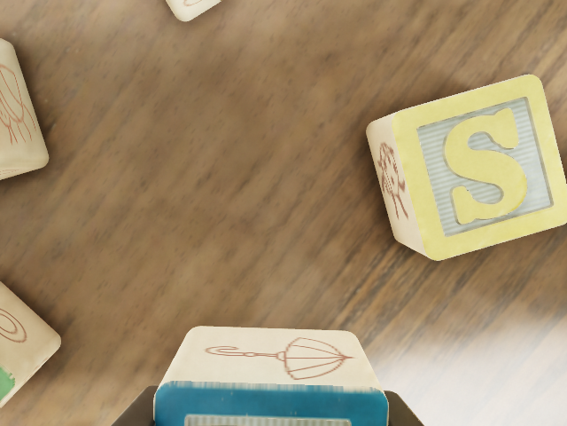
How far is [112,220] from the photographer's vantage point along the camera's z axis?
151 mm

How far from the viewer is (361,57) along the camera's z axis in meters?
0.150

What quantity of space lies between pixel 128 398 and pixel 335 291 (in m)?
0.056

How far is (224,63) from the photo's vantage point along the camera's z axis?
14.9 cm

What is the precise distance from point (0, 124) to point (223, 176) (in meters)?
0.050

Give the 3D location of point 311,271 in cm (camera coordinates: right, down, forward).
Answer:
(0.7, 1.4, 15.3)

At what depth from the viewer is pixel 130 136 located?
14.9 cm

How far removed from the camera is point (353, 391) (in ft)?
0.266

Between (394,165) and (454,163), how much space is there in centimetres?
1.2

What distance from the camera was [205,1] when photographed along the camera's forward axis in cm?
14.0

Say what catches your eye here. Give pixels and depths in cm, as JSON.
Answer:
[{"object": "letter block", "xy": [491, 134], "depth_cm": 12.2}]

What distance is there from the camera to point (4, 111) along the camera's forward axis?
12.8 centimetres

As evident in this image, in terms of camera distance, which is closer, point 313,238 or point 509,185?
point 509,185

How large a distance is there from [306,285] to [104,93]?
2.58 inches

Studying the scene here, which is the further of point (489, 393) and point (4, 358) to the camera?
point (489, 393)

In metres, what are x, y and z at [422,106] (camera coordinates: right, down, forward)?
(0.026, -0.020, 0.121)

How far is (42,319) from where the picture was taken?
0.152 metres

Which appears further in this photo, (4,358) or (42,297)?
(42,297)
